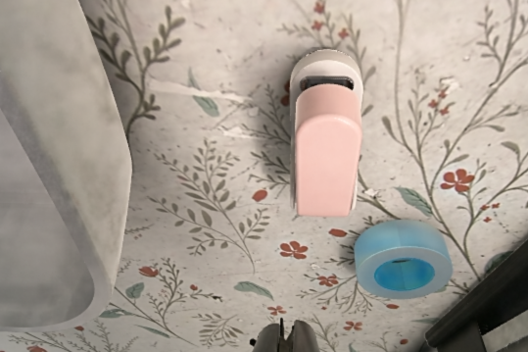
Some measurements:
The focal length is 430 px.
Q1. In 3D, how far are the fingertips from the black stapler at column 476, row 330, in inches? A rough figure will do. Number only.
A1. 8

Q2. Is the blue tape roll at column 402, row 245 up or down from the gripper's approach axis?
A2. down

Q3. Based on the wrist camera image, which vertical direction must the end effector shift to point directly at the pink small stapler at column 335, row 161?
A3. up

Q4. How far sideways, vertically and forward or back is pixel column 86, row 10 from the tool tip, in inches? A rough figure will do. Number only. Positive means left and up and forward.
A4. 3, 2, 4

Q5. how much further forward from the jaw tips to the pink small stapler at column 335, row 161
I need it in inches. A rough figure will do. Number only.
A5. 2

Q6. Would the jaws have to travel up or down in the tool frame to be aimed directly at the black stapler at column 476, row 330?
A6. down

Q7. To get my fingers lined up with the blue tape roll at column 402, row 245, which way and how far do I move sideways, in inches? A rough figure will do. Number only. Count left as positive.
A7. -2

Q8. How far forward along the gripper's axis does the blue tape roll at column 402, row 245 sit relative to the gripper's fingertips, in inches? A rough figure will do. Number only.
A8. 4

